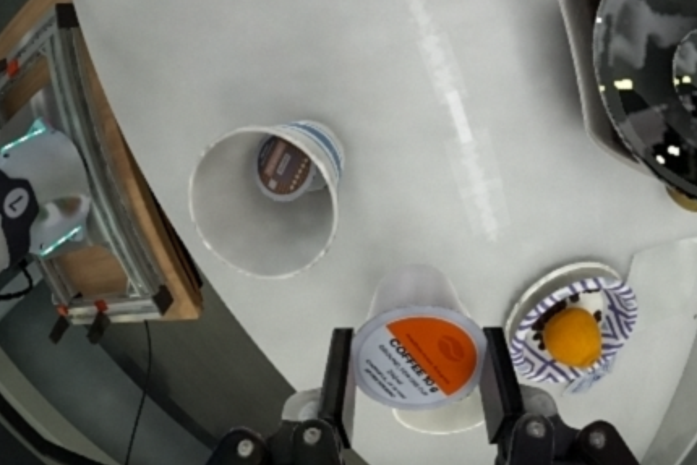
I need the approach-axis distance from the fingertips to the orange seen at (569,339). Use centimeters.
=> Approx. 11.5 centimeters.
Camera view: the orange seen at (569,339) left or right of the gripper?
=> I'm going with right.
